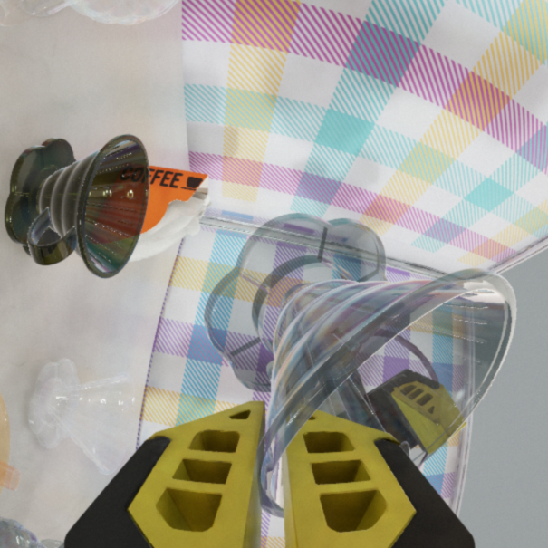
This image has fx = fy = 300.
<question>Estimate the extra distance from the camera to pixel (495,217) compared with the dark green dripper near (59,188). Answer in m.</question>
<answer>0.413</answer>
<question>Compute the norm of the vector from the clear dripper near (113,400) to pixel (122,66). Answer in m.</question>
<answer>0.362</answer>
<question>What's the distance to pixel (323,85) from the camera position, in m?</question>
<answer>0.413</answer>
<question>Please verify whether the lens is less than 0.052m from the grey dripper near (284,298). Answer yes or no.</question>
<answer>no</answer>
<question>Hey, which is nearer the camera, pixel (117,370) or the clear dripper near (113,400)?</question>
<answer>clear dripper near (113,400)</answer>
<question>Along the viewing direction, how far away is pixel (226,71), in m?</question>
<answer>0.409</answer>
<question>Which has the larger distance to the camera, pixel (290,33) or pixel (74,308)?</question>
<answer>pixel (290,33)</answer>
